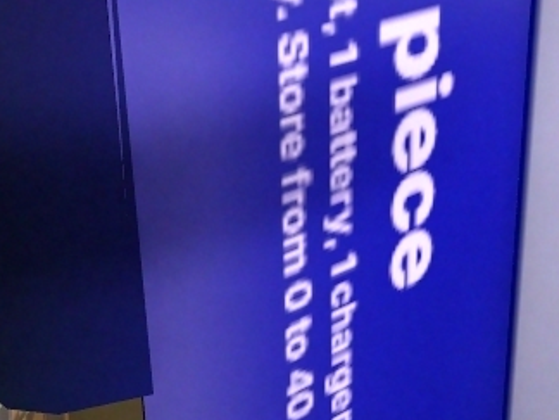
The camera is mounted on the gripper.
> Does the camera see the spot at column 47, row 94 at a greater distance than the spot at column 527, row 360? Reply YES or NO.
NO.
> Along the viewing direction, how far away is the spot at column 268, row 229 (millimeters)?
107
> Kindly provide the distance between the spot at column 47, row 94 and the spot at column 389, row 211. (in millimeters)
45
